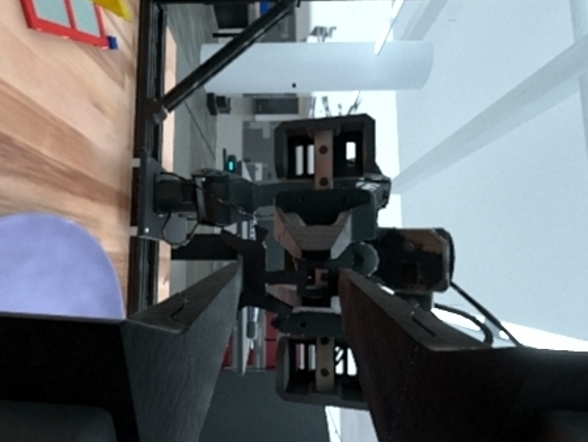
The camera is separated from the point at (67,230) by 25.3cm.
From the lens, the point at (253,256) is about 11.0cm away.
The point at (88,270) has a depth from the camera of 29.8cm.
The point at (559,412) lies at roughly 4.1cm from the camera.
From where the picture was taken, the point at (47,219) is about 22.5cm away.
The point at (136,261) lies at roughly 42.1cm from the camera.
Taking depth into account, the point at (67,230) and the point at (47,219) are 3.1cm apart.
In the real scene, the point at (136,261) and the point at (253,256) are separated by 38.8cm, point to point.
